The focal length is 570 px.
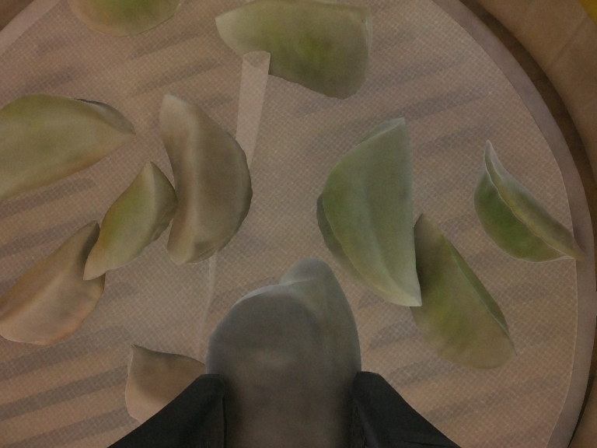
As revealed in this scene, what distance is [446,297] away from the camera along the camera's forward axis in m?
0.174

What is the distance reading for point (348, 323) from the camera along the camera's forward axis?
0.370 feet

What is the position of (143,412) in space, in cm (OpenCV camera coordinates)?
(-4.7, 5.7, 17.4)

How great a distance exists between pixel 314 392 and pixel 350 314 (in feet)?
0.067

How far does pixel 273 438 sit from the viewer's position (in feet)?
0.360

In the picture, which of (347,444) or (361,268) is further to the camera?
(361,268)

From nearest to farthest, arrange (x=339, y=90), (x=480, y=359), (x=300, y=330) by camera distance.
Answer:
(x=300, y=330) < (x=480, y=359) < (x=339, y=90)

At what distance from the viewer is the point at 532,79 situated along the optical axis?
0.195 metres

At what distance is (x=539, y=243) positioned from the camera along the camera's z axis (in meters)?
0.169

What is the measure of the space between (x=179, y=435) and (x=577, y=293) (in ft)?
0.472

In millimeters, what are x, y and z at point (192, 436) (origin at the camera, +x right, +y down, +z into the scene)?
(-16, 33, 88)

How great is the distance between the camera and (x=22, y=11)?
0.212 meters

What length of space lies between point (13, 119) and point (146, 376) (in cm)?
9.2

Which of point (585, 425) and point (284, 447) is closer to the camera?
point (284, 447)

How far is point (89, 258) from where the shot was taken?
0.186m

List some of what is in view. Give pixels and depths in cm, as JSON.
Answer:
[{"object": "greyish brown dumpling", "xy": [188, 146], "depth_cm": 18.5}, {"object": "green dumpling", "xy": [527, 237], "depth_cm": 17.1}]

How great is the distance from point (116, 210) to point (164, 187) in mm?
17

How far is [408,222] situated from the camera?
0.573ft
